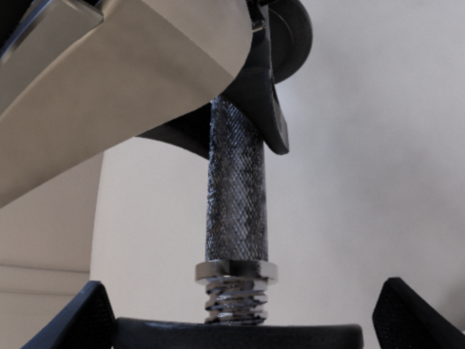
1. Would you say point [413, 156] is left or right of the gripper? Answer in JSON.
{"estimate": "right"}
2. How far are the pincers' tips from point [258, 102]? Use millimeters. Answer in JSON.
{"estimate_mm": 74}
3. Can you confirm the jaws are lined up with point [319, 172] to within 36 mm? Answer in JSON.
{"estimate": false}
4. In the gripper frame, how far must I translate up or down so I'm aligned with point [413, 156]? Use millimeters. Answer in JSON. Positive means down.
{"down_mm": -26}
